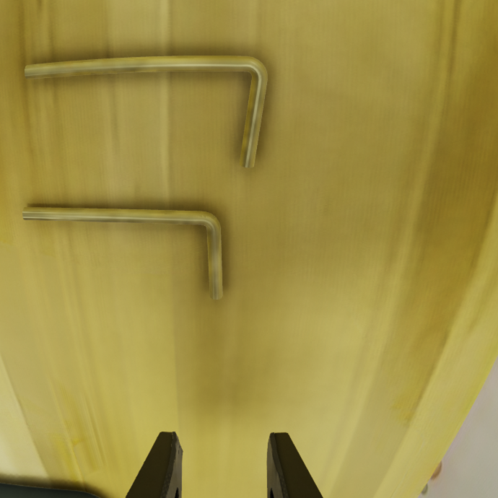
Query: fingertips—the hex key near x=255, y=72 distance?
A. 2 inches
B. 18 inches
C. 5 inches
D. 9 inches
Result: C
